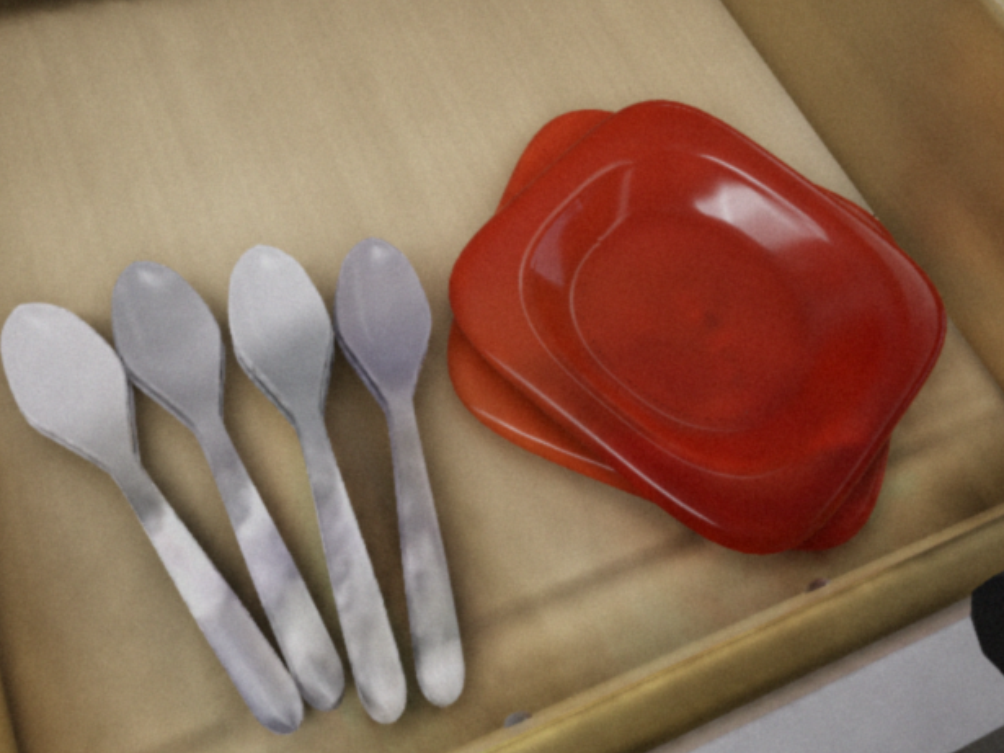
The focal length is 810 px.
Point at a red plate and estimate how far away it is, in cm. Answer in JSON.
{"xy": [693, 368], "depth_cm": 28.7}
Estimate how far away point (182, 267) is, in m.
0.285
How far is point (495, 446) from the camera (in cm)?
27.2
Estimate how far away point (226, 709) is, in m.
0.230
